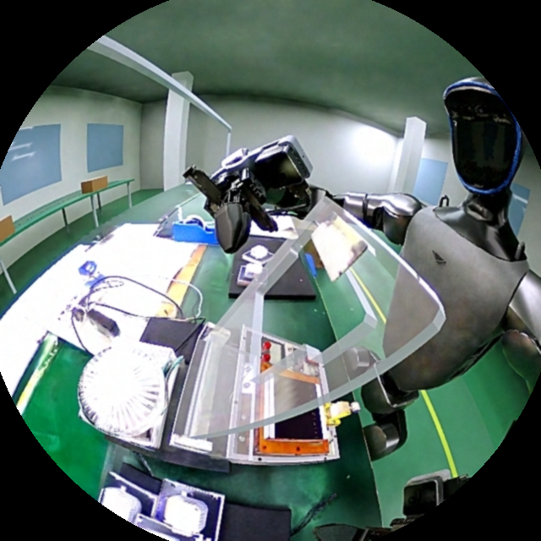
Operator: Which has the larger depth value, the white fan near (123, 399) or the wooden board near (186, 273)? Answer in a sentence.
Robot: I think the wooden board.
Operator: The clear fixture near (397, 305): more than 30 mm from the lens or not?
Robot: Yes.
Operator: In terms of depth, which comes first from the camera: pixel (274, 159) or pixel (288, 232)? Answer in a sentence.
Robot: Pixel (274, 159) sits closer.
Operator: how far the clear fixture near (397, 305) from the white fan near (123, 399)
Tell me briefly.
Robot: approx 264 mm
Operator: Of pixel (185, 93) and pixel (336, 296), which is a longer way from the camera? Answer in a sentence.
Robot: Pixel (336, 296) is farther.
Operator: nearer the camera? pixel (434, 352) or pixel (286, 353)
Answer in a sentence.
Robot: Pixel (434, 352) sits closer.
Operator: distance from camera to pixel (134, 312)? Tell me briefly.
Robot: 434 mm.
